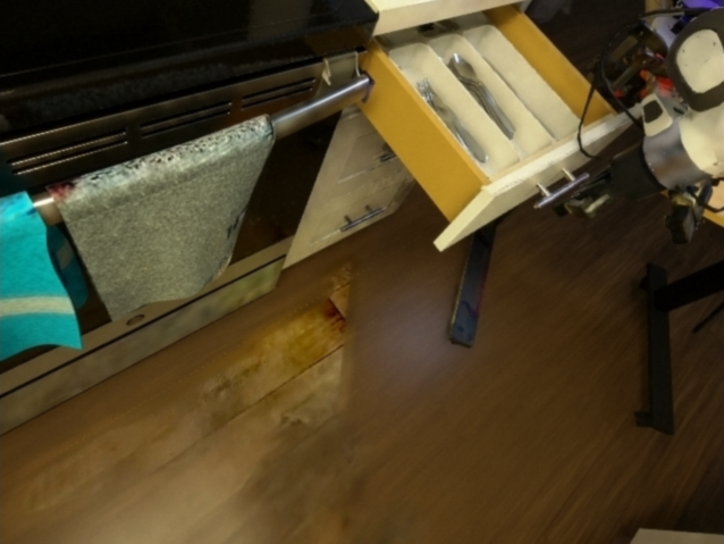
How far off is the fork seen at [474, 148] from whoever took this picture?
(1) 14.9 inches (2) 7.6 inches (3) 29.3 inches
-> (3) 29.3 inches
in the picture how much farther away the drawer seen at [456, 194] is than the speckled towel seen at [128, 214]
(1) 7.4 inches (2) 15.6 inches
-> (1) 7.4 inches
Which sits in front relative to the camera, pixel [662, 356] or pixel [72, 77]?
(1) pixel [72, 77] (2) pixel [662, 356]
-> (1) pixel [72, 77]
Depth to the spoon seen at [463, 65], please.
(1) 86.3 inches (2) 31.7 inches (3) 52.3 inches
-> (2) 31.7 inches
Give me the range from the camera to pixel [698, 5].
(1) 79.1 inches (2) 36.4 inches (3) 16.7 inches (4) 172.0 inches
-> (2) 36.4 inches
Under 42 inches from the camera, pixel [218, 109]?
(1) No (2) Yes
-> (2) Yes
